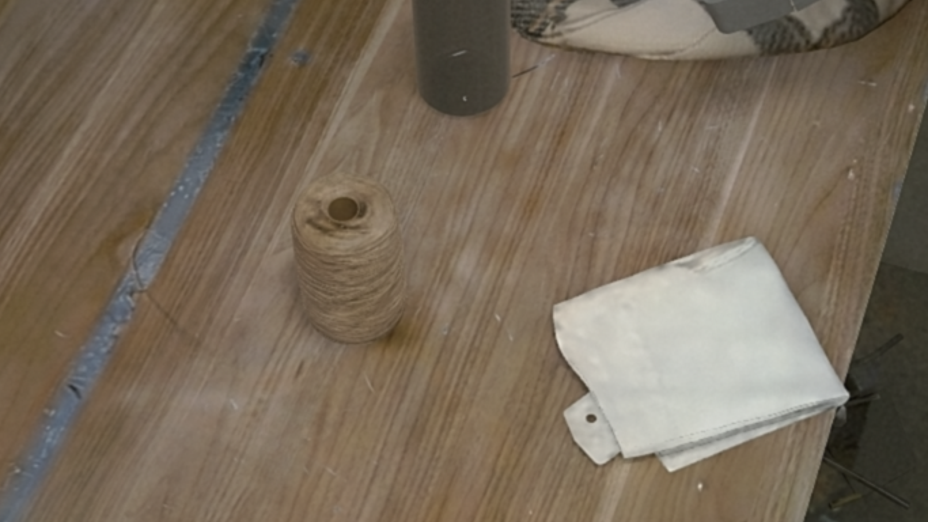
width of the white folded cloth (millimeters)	165
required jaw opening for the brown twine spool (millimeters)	68
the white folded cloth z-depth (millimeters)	1141
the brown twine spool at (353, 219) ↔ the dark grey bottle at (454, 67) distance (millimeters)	186
